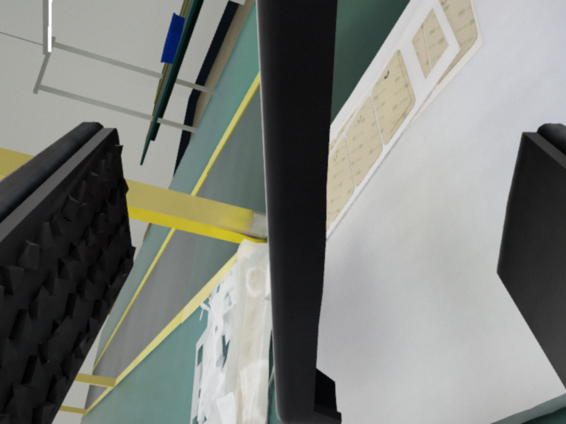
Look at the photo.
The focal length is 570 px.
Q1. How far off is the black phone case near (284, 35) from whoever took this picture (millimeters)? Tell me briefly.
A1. The black phone case near (284, 35) has a depth from the camera of 51mm.

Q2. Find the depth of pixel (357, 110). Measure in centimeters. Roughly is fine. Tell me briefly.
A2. Pixel (357, 110) appears at a camera distance of 58cm.

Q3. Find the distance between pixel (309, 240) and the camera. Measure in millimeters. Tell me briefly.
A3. The camera sees pixel (309, 240) at a depth of 71mm.

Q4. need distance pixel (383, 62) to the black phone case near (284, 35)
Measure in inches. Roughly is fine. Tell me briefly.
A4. The estimated distance from the black phone case near (284, 35) to pixel (383, 62) is 21in.

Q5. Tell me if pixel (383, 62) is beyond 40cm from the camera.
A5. Yes

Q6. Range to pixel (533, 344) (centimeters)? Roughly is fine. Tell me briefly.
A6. Pixel (533, 344) appears at a camera distance of 30cm.

